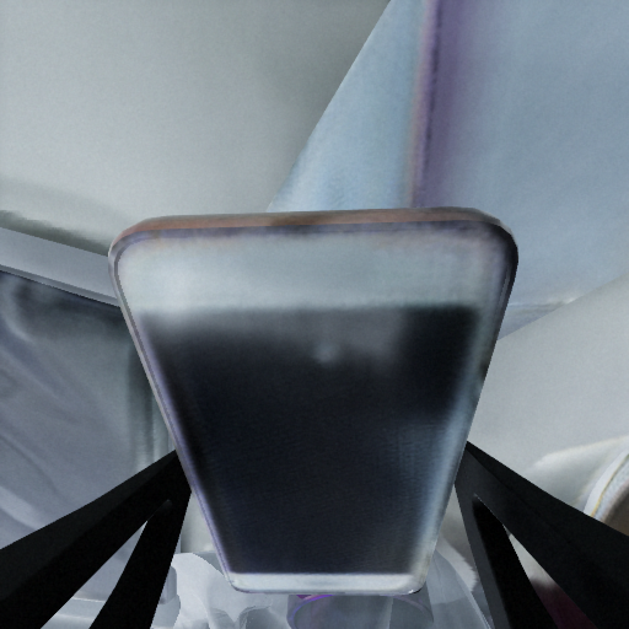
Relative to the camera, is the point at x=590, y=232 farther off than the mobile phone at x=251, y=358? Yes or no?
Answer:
Yes.
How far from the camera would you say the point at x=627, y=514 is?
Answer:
187 mm.
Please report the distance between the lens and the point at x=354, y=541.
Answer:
125 mm.
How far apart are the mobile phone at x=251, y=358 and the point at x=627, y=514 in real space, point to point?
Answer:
230 mm.
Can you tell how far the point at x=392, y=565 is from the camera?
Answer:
134 mm.
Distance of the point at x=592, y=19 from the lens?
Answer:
99 mm.
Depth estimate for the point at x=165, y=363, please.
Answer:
82 mm.
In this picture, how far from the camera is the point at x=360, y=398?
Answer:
87 mm.
